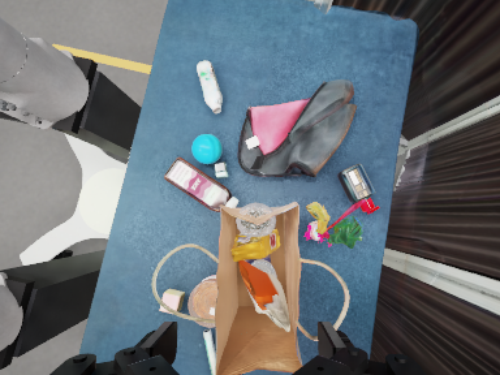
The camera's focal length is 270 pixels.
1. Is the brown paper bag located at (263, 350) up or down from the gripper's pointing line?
Down.
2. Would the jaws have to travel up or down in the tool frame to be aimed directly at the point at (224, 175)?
Up.
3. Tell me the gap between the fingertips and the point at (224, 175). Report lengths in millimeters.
432 mm.
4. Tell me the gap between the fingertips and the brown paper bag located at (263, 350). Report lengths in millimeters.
227 mm.
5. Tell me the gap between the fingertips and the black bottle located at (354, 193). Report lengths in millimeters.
446 mm.
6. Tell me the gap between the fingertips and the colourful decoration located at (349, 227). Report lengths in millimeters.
329 mm.
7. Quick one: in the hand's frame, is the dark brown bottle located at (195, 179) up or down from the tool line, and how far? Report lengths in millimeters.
Up by 153 mm.
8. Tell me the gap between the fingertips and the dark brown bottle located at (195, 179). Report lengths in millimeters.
423 mm.
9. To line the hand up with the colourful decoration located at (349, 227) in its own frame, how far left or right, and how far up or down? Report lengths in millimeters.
Right by 154 mm, then up by 58 mm.
